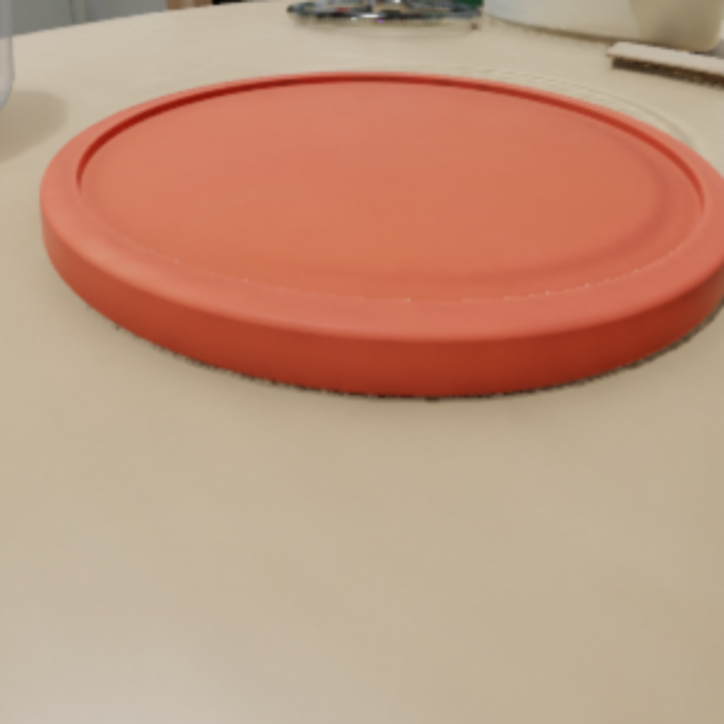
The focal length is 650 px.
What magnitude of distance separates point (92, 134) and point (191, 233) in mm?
62

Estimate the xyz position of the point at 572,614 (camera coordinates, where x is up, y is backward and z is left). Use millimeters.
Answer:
(-25, -58, -20)

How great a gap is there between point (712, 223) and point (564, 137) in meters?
0.060

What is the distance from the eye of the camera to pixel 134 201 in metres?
0.114

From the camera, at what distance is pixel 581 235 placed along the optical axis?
0.107m

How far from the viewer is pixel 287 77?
7.57 inches

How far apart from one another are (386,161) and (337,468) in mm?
83

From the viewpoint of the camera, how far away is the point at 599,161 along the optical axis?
5.51 inches

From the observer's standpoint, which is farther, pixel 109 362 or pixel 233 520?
pixel 109 362

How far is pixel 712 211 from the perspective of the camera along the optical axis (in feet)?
0.366

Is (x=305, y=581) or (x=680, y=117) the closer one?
(x=305, y=581)

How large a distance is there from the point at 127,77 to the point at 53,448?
22.0 cm

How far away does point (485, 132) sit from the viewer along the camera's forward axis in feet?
0.510

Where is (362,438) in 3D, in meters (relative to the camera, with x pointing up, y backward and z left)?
(-0.009, -0.078, 0.000)

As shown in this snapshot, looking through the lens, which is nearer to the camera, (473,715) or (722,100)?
(473,715)

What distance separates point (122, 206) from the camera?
0.368ft

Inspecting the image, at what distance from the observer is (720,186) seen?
0.403 feet
